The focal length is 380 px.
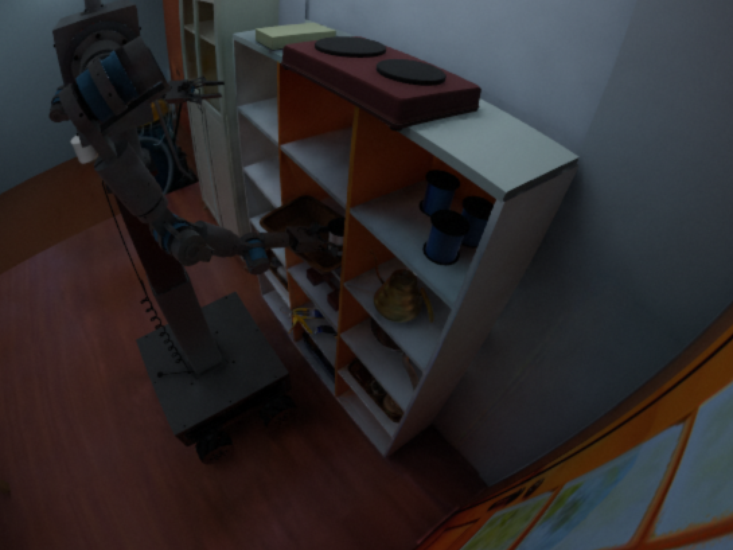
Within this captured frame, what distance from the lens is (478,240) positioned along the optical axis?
3.010 ft

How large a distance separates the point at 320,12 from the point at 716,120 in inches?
52.23

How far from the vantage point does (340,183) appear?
1.065 meters

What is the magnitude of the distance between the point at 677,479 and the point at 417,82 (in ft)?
2.545

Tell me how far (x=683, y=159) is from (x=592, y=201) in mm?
240

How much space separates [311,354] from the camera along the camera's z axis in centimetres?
202.6

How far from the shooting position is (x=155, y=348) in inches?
63.31

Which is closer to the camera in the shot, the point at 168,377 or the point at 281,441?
the point at 168,377

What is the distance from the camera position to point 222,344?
1.673 metres

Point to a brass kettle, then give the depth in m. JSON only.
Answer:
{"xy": [385, 299], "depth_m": 1.103}

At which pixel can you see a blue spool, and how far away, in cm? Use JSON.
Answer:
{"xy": [449, 233], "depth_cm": 80.9}

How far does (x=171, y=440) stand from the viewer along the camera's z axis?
1.618 metres

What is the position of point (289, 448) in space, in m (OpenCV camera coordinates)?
(-0.373, 0.834, 1.686)

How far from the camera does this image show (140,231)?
96.5 centimetres

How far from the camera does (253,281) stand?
7.708 ft

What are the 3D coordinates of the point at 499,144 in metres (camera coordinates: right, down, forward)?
(0.258, -0.255, 0.684)

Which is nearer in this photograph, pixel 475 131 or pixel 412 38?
pixel 475 131

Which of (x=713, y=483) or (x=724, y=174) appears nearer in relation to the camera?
(x=713, y=483)

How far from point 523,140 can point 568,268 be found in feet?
1.139
